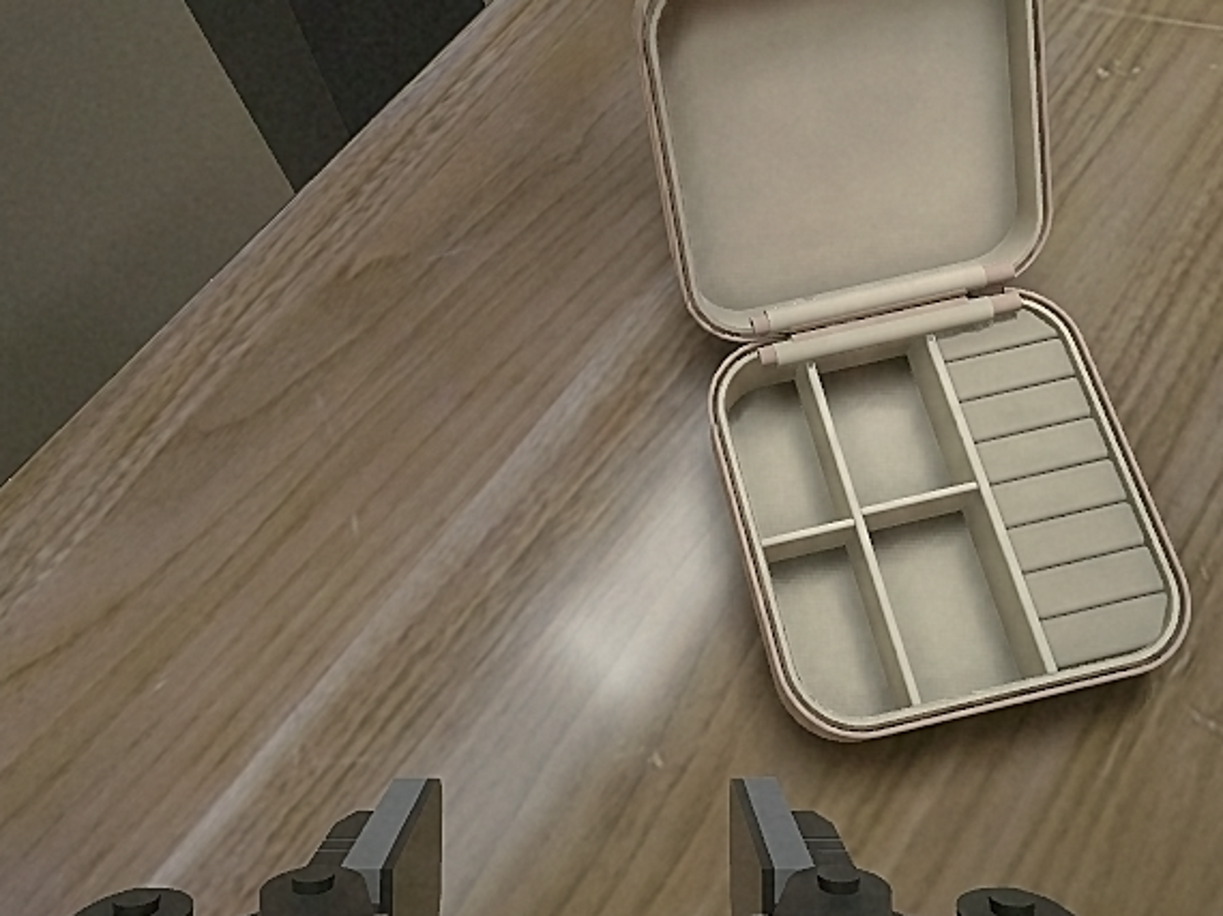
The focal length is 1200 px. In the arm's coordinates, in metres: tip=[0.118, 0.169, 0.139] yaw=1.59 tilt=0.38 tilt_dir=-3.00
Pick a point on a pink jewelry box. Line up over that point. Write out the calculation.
Pink jewelry box: at (870, 522)
Going straight down, the gripper lands at: (621, 858)
Error right in the image ≈ 0.065 m
Error up in the image ≈ 0.078 m
Image right, in the arm's axes = (cos(yaw), sin(yaw)) = (cos(1.59), sin(1.59)) = (-0.019, 1.000)
Image up, in the arm's axes = (-sin(yaw), cos(yaw)) = (-1.000, -0.019)
Move = error right · image right + error up · image up = 0.065 · (-0.019, 1.000) + 0.078 · (-1.000, -0.019) = (-0.079, 0.064) m
New position = tip + move = (0.118, 0.169) + (-0.079, 0.064) = (0.039, 0.233) m
Length of the move = √((-0.079)² + 0.064²) = 0.102 m
Already lined up (within 0.02 m)? 0.102 ≥ 0.02, so no
